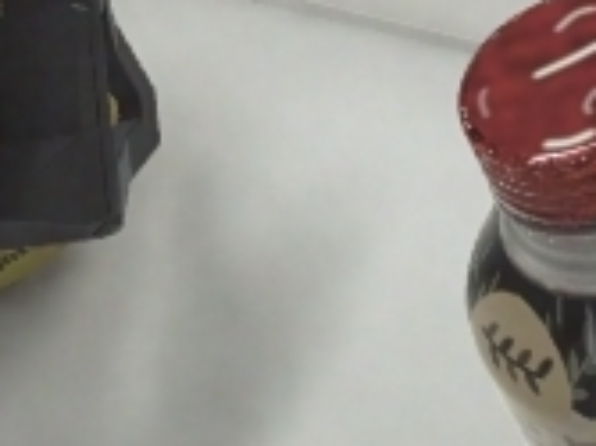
<question>Please report the distance between the lens and pixel <112, 401>.</question>
<answer>615 mm</answer>
<question>Please identify which of pixel <208, 401> and pixel <565, 215> is nearest the camera.</question>
<answer>pixel <565, 215></answer>
<question>Pixel <108, 347> and pixel <112, 401>: distance?</question>
<answer>16 mm</answer>
<question>I'd like to know which is nearer the camera: pixel <365, 322> or pixel <519, 297>.</question>
<answer>pixel <519, 297></answer>
<question>pixel <273, 208> further than 280 mm from cam
Return a boolean.</question>
<answer>true</answer>
<question>What is the direct line distance between pixel <208, 401> and pixel <519, 297>?</question>
<answer>161 mm</answer>
